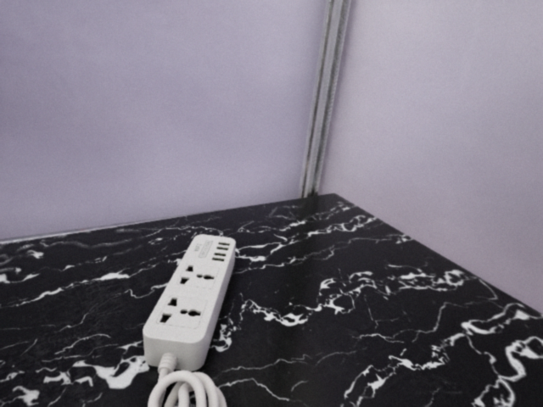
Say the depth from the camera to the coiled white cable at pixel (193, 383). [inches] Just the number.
8.8

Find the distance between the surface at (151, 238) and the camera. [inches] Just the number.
17.2

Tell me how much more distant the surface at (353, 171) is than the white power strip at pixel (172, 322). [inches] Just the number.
13.4

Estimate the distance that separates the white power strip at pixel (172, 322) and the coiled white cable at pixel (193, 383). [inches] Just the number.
2.3

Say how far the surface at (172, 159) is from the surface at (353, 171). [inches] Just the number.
12.4

